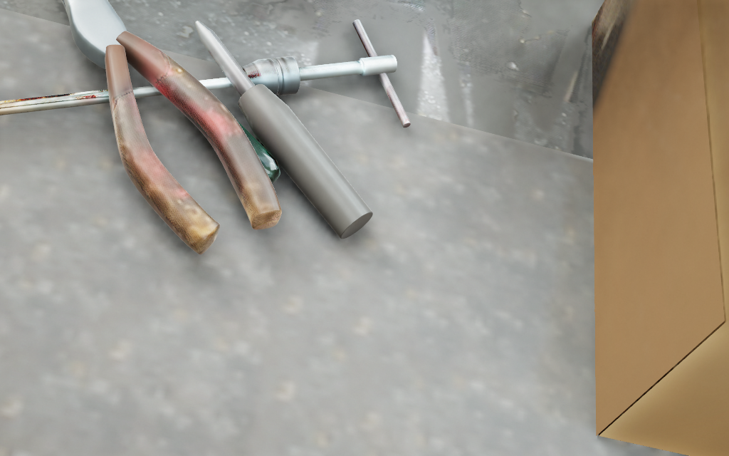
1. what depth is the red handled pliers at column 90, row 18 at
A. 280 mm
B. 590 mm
B
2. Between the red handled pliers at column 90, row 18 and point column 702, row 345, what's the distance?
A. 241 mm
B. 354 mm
B
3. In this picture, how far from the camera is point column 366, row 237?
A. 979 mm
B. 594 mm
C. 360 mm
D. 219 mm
B
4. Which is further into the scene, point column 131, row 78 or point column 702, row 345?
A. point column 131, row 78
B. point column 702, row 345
A
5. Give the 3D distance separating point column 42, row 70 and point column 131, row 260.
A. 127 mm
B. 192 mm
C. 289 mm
A
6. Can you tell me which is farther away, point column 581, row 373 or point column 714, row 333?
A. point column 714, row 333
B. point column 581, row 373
B
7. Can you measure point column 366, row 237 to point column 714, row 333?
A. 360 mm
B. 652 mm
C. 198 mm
C
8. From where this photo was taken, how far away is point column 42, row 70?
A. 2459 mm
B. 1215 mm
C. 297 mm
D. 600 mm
D
